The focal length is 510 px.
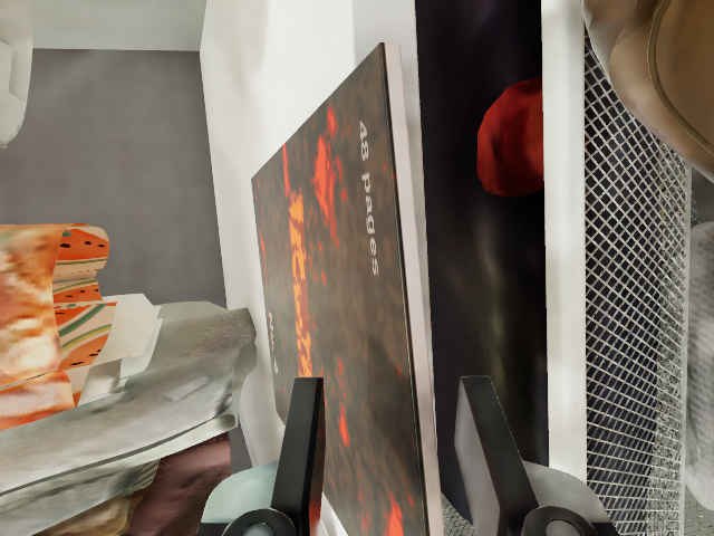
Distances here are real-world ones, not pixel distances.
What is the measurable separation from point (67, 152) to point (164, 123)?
11.8 centimetres

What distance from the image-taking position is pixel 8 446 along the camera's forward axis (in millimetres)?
270

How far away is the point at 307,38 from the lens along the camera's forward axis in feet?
0.564

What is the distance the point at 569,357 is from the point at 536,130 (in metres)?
0.094

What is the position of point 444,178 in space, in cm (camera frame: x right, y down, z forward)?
(5.3, -5.4, 30.8)

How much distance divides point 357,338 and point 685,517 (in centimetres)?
40.6

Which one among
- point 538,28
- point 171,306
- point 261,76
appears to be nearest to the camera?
point 538,28

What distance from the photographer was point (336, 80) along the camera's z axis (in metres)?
0.148

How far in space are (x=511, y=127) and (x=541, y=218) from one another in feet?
0.143

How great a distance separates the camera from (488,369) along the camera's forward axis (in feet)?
0.987

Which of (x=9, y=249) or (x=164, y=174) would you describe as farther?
(x=164, y=174)

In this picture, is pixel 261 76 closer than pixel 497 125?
No

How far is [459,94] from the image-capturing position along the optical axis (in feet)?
0.942

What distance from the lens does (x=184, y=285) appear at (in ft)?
2.228

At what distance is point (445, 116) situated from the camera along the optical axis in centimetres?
30.3

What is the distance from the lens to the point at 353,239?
13.3cm

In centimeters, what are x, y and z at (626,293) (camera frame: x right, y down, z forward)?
(10.8, 1.0, 20.6)
